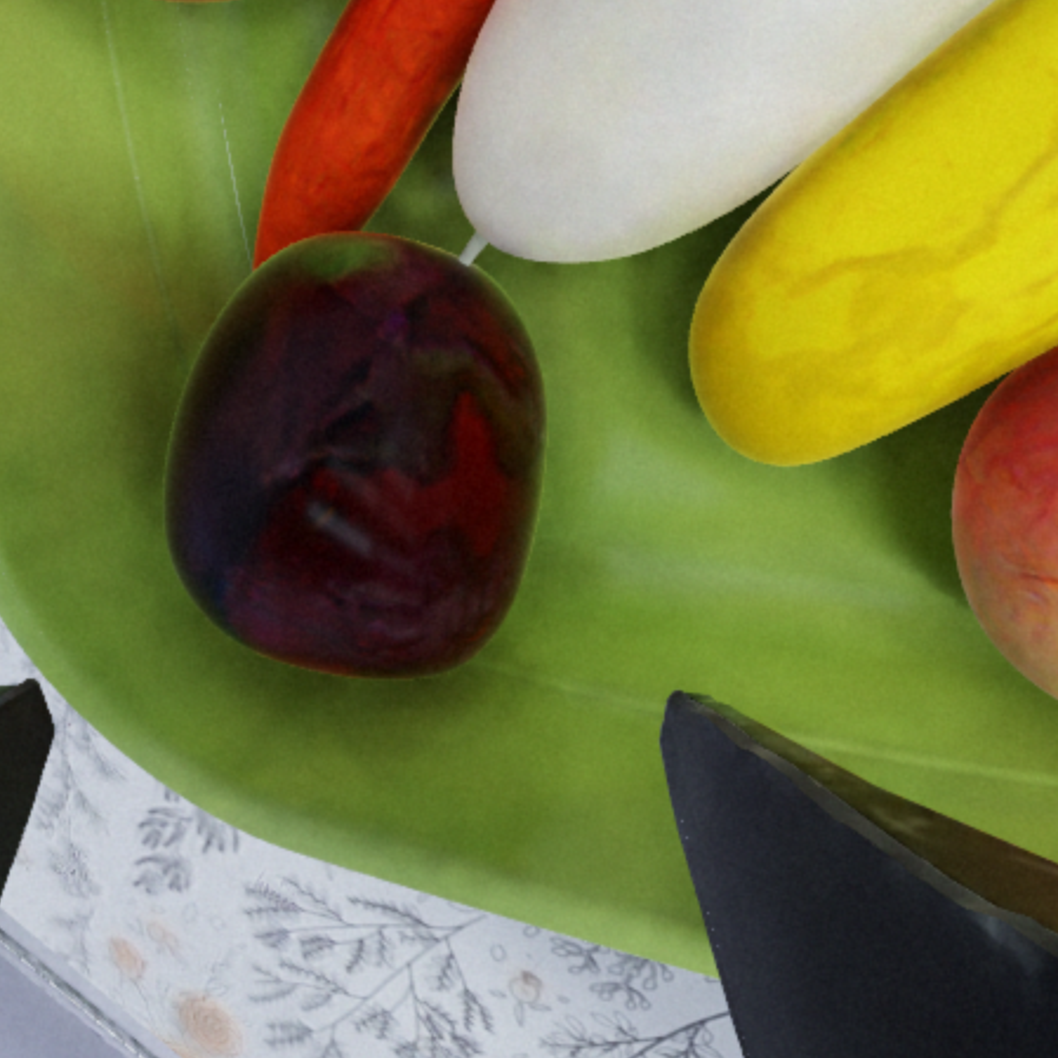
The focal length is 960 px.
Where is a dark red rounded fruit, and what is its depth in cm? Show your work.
Pixel: (420, 418)
Edges: (315, 671), (402, 238)
Size in the image = sqrt((402 - 315)^2 + (671 - 238)^2) = 442 px
Actual size: about 8.0 cm
Distance = focal length * actual size / size in the image = 960 * 8.0 / 442 = 17.4 cm
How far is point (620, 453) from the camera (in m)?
0.21
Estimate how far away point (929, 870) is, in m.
0.07
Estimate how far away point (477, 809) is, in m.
0.17
